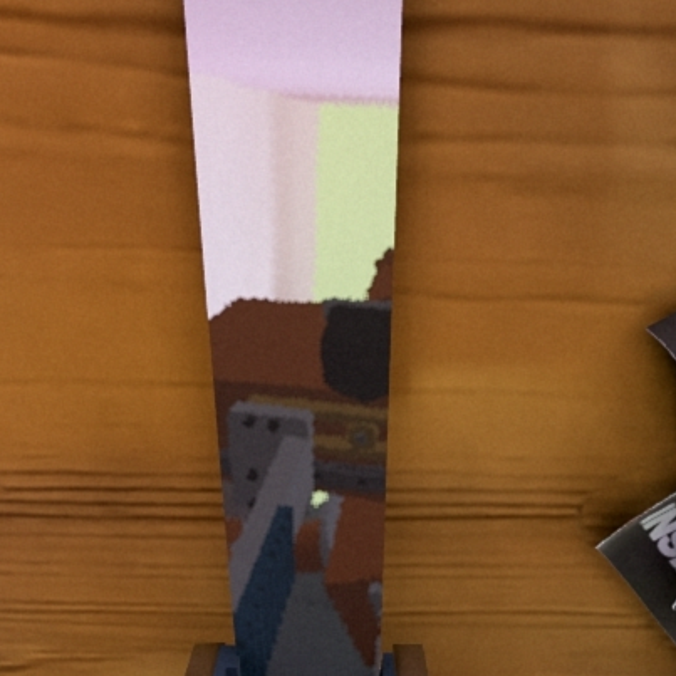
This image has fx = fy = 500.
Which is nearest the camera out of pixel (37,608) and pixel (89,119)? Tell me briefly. It looks like pixel (89,119) is nearer.
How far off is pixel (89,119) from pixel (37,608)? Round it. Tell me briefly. It comes to 12 cm.
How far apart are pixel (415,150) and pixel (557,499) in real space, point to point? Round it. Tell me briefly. My estimate is 9 cm.
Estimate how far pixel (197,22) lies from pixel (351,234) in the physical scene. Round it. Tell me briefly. They're about 3 cm apart.
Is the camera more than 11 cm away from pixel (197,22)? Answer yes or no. No.
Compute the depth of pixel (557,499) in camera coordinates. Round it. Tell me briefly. Somewhere near 12 cm.
